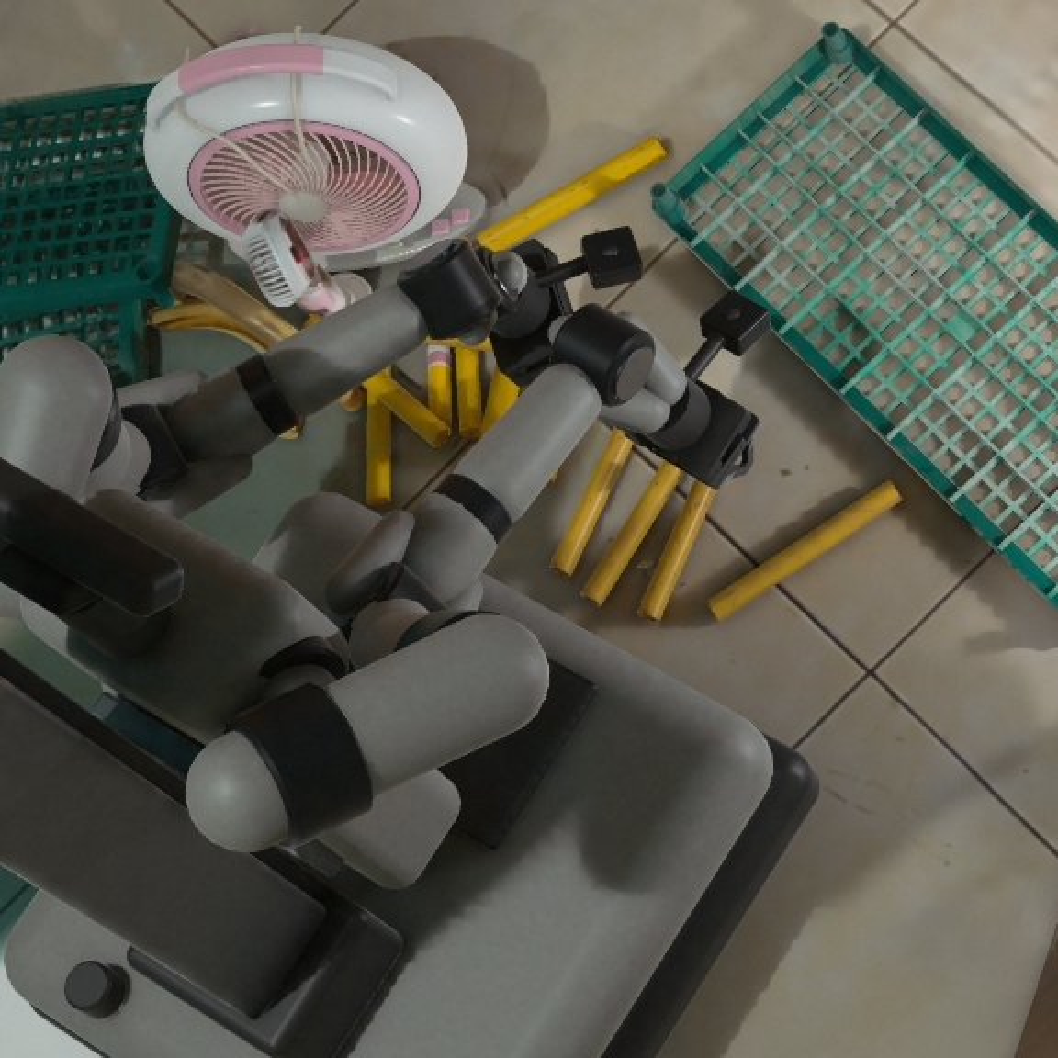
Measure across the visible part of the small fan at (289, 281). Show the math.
Real span ≈ 5.3 cm
Endpoints: (271, 303), (312, 255)
Apparent span = sqrt((312 - 271)^2 + (303 - 255)^2) = 63 px
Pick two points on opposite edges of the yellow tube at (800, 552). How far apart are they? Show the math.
Real span ≈ 17.8 cm
Endpoints: (713, 611), (896, 489)
Apparent span = sqrt((896 - 713)^2 + (611 - 489)^2) = 220 px
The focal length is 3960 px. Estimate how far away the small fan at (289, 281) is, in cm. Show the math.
Distance = focal length * real span / apparent span = 3960 * 5.3 / 63 = 333.1 cm
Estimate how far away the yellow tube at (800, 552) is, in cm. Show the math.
Distance = focal length * real span / apparent span = 3960 * 17.8 / 220 = 320.4 cm
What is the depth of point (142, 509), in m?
2.684
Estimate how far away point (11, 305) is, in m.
3.459
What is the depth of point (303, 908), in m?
2.906
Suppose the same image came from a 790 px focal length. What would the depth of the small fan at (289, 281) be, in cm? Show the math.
Distance = focal length * real span / apparent span = 790 * 5.3 / 63 = 66.5 cm
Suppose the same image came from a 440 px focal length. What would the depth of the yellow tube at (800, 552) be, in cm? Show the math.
Distance = focal length * real span / apparent span = 440 * 17.8 / 220 = 35.6 cm
